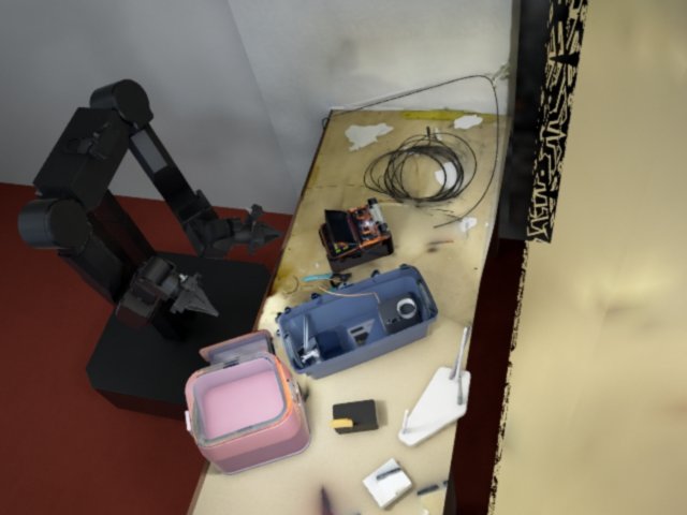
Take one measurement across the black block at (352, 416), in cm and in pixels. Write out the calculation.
True span ≈ 7.3 cm
Opposite edges: (351, 402), (355, 432)
Span in pixels = √((355 - 351)² + (432 - 402)²) = 30 px
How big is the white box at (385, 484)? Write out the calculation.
True span ≈ 8.9 cm
Opposite edges: (371, 495), (402, 472)
Span in pixels = √((402 - 371)² + (495 - 472)²) = 39 px
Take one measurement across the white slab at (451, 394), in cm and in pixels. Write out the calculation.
True span ≈ 10.6 cm
Opposite edges: (431, 380), (466, 405)
Span in pixels = √((466 - 431)² + (405 - 380)²) = 43 px
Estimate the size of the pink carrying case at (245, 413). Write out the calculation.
True span ≈ 33.5 cm
Opposite edges: (222, 342), (262, 465)
Span in pixels = √((262 - 222)² + (465 - 342)²) = 129 px
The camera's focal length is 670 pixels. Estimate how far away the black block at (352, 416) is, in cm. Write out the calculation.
Distance from the camera = focal length × true span / span in pixels = 670 × 7.3 / 30 = 163.0 cm
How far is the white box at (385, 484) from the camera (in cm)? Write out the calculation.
Distance from the camera = focal length × true span / span in pixels = 670 × 8.9 / 39 = 152.9 cm
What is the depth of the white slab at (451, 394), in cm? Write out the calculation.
Distance from the camera = focal length × true span / span in pixels = 670 × 10.6 / 43 = 165.2 cm
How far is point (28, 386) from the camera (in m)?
2.784
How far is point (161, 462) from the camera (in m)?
2.506
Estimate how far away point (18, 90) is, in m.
2.774
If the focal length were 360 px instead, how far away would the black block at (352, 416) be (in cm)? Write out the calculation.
Distance from the camera = focal length × true span / span in pixels = 360 × 7.3 / 30 = 87.6 cm
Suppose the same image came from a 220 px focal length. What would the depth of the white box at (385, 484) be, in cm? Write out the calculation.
Distance from the camera = focal length × true span / span in pixels = 220 × 8.9 / 39 = 50.2 cm
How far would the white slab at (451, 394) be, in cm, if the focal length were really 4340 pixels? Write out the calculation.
Distance from the camera = focal length × true span / span in pixels = 4340 × 10.6 / 43 = 1069.9 cm
